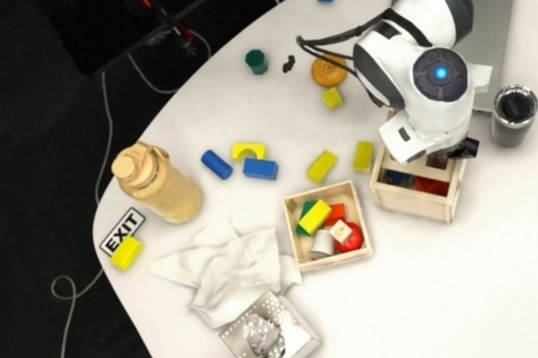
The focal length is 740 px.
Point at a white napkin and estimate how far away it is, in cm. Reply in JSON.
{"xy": [215, 302], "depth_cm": 128.5}
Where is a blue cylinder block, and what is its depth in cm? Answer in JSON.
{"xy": [223, 169], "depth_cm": 141.5}
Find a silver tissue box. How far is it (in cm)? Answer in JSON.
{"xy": [283, 340], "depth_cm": 120.3}
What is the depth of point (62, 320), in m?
2.161
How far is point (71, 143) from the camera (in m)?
2.319
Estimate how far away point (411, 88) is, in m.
0.929
